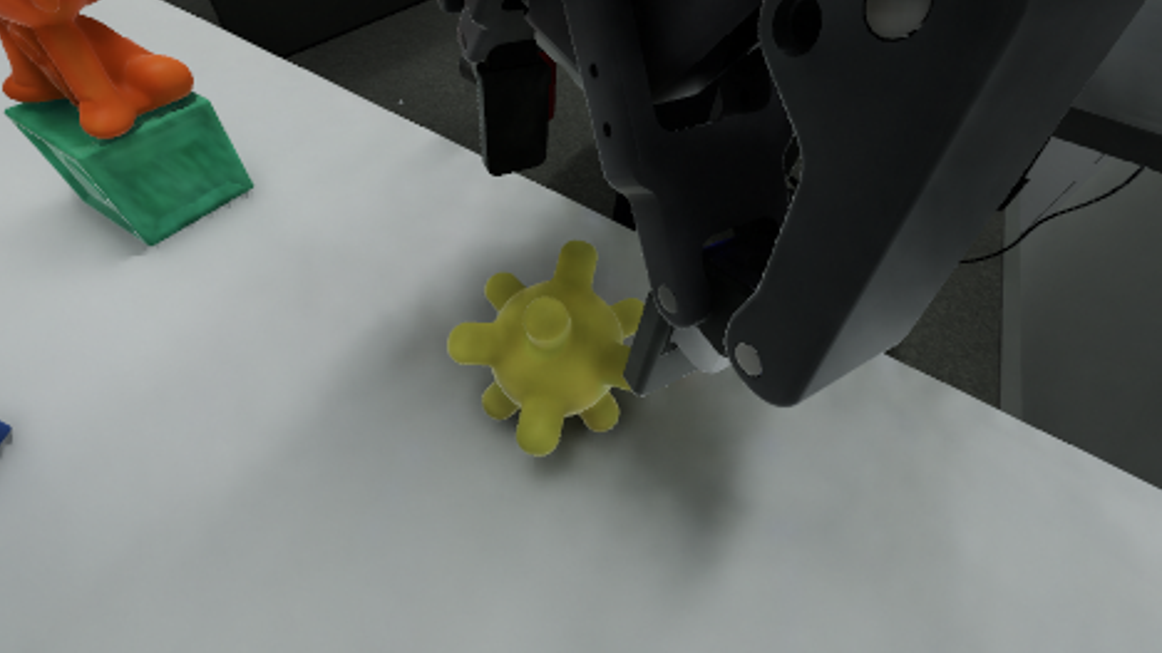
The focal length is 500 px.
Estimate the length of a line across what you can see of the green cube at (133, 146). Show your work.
True span ≈ 8.0 cm
Opposite edges: (69, 183), (210, 102)
Apparent span = √((210 - 69)² + (183 - 102)²) = 163 px
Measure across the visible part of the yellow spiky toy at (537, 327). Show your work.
True span ≈ 7.3 cm
Opposite edges: (491, 276), (617, 416)
Apparent span = √((617 - 491)² + (416 - 276)²) = 188 px
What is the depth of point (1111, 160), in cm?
105.7
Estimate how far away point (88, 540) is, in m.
0.16
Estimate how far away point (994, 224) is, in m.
1.35
